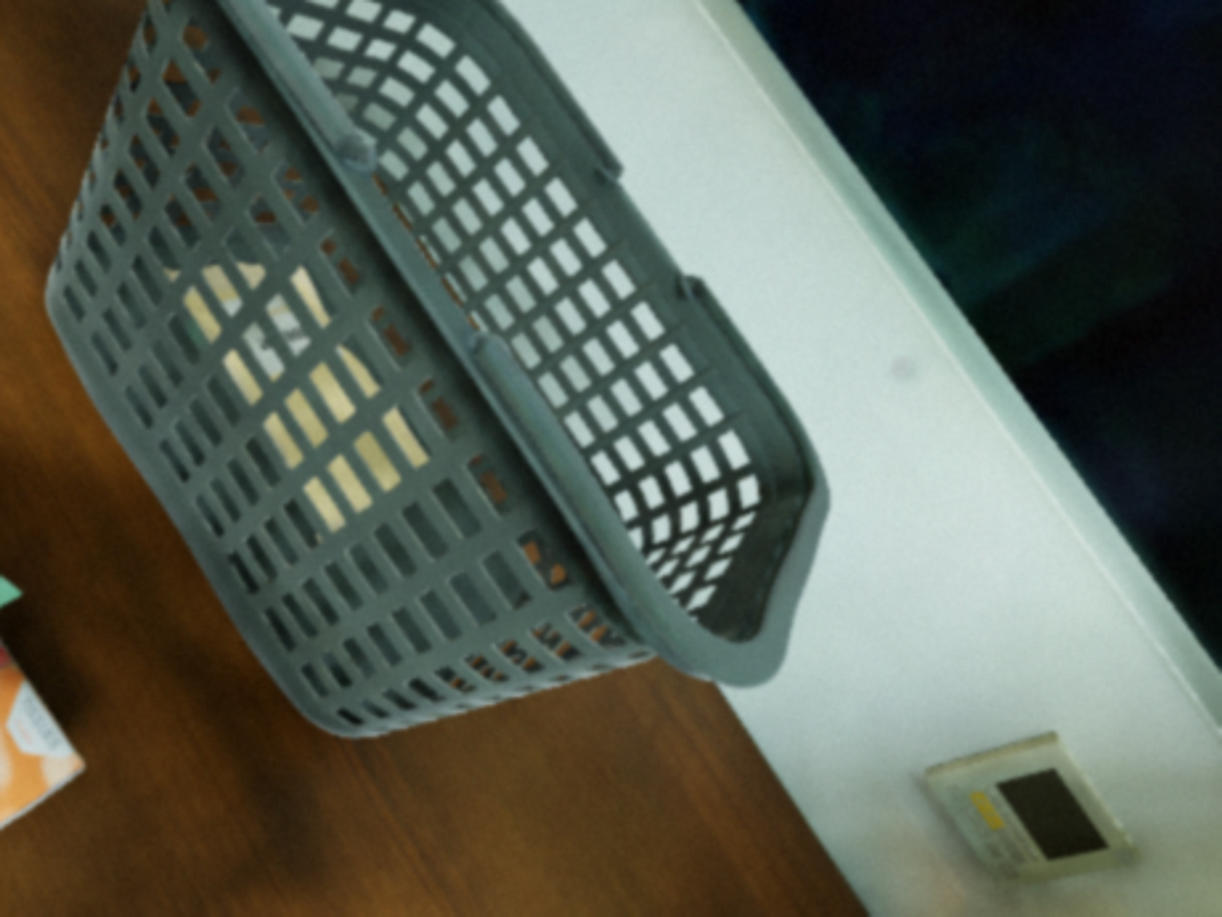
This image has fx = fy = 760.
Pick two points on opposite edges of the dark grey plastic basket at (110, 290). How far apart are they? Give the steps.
Real size: about 36.0 cm
Edge pixels: (159, 500), (622, 175)
Size in pixels = sqrt((622 - 159)^2 + (500 - 175)^2) = 566 px
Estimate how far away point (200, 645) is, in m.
0.43
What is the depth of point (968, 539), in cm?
66.0
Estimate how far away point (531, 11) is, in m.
0.73
